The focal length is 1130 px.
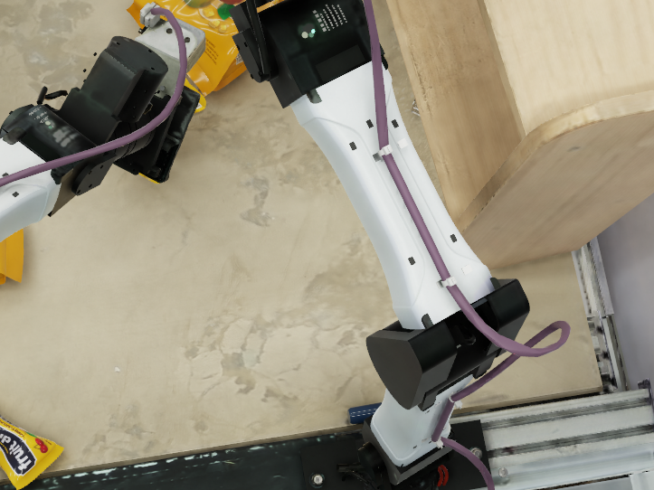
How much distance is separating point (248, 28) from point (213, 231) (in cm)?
51.9

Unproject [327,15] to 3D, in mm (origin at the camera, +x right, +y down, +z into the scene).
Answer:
(1, -152, 751)

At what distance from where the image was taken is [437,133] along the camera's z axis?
3.556 feet

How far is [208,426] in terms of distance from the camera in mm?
1186

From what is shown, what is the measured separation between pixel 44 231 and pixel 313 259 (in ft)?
0.964

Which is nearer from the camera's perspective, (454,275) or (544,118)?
(454,275)

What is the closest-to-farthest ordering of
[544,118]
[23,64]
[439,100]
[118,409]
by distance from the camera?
[544,118], [439,100], [118,409], [23,64]

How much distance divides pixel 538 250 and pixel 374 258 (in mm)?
180

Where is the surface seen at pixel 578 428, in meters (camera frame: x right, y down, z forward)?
(0.277, 0.203, 1.239)

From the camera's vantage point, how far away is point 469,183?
107.3 cm

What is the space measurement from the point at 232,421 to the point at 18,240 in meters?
0.295

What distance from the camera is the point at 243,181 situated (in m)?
1.264

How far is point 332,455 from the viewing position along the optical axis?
1.183 metres

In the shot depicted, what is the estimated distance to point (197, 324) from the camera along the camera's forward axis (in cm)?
121.4

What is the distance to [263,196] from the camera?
126.3 cm

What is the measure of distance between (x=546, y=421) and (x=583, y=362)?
0.082 metres

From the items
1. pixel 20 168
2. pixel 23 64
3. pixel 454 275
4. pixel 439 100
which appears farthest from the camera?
pixel 23 64

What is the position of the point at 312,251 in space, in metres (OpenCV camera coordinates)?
(-0.016, 0.008, 1.253)

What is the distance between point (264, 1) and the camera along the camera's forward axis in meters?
0.743

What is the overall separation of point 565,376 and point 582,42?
0.487 m

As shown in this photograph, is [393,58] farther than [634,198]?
Yes

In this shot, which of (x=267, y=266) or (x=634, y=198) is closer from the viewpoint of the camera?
(x=634, y=198)

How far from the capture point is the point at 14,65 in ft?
4.148
